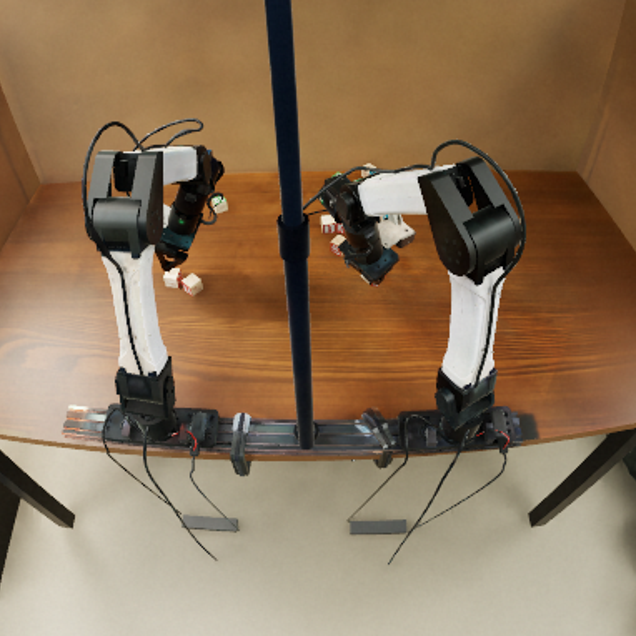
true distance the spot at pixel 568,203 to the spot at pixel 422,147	430 millimeters
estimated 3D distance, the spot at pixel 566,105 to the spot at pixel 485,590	1366 millimeters
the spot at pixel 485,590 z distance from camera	1339 millimeters
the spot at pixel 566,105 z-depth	1192 millimeters
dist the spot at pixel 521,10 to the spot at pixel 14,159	1366 millimeters
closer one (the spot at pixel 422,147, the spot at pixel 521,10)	the spot at pixel 521,10
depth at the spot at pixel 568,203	1260 millimeters
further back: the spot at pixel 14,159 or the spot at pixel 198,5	the spot at pixel 14,159
